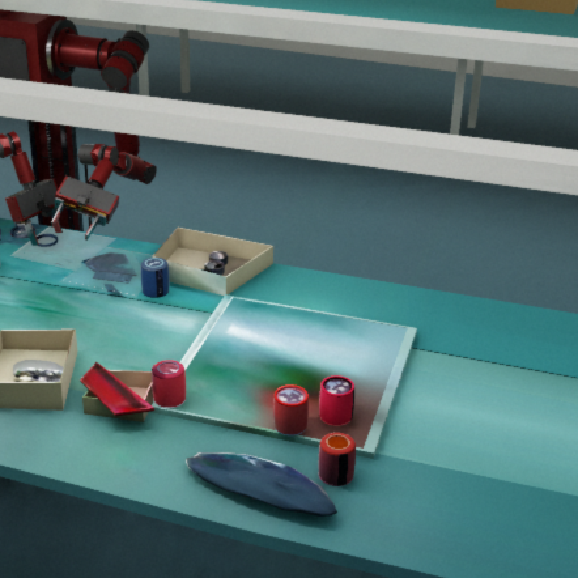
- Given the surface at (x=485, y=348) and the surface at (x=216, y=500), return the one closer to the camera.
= surface at (x=216, y=500)
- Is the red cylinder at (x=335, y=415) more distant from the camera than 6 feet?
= Yes
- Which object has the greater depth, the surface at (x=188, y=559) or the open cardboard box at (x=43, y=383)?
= surface at (x=188, y=559)
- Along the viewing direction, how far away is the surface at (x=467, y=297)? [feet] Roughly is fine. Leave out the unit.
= 10
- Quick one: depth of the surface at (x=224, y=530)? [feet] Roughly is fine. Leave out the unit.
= 7
